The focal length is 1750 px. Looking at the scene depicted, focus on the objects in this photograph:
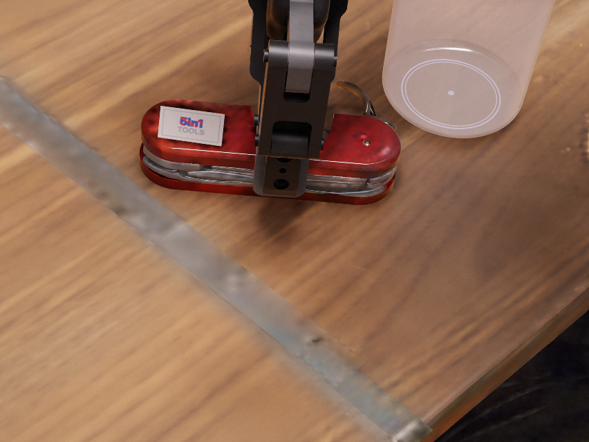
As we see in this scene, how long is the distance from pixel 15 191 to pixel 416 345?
18.8cm

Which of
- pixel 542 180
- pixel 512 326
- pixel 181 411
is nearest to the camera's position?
pixel 181 411

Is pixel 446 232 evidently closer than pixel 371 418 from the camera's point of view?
No

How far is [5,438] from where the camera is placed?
0.679m

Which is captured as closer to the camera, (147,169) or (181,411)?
(181,411)

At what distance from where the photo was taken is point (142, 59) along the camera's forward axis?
832mm

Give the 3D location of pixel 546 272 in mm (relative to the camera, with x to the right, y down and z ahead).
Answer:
(110, 23, 767)

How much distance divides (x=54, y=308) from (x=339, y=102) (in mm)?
182

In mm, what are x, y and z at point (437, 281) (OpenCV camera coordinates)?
(62, 26, 757)

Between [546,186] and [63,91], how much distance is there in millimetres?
226

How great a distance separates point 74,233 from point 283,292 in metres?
0.094

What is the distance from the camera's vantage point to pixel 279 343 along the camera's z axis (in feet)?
2.378

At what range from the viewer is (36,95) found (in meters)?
0.808

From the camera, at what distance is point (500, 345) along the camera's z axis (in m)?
0.736

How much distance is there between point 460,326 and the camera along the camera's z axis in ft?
2.432

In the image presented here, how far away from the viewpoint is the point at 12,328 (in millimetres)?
715

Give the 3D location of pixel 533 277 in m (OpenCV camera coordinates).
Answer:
(0.104, 0.025, 0.764)

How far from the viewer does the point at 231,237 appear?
761 millimetres

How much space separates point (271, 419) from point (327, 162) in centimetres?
12.4

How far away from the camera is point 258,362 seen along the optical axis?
717 millimetres

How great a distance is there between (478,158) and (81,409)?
230 mm

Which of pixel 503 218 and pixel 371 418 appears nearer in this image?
pixel 371 418

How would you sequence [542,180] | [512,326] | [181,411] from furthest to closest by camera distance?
[542,180]
[512,326]
[181,411]
